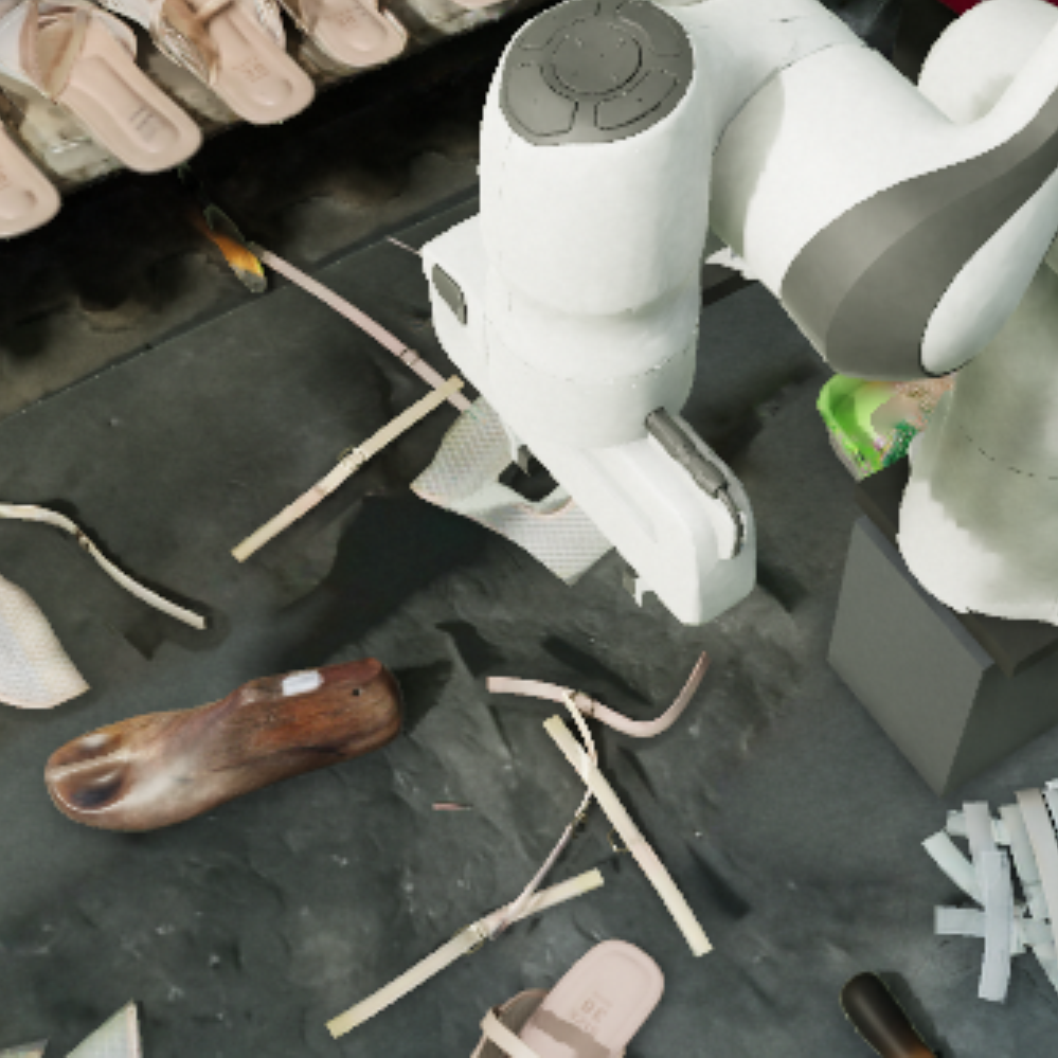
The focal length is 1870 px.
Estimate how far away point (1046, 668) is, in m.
1.29
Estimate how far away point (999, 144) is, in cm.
68.3
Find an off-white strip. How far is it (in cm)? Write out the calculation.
Position in the image: (1024, 846)
Opposite edges: (1010, 807), (1041, 919)
Apparent size = √((1041 - 1010)² + (919 - 807)²) = 116 px
True size ≈ 8.5 cm
Distance from the camera = focal length · true size / apparent size = 1870 · 8.5 / 116 = 137.0 cm
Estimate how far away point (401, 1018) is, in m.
1.25
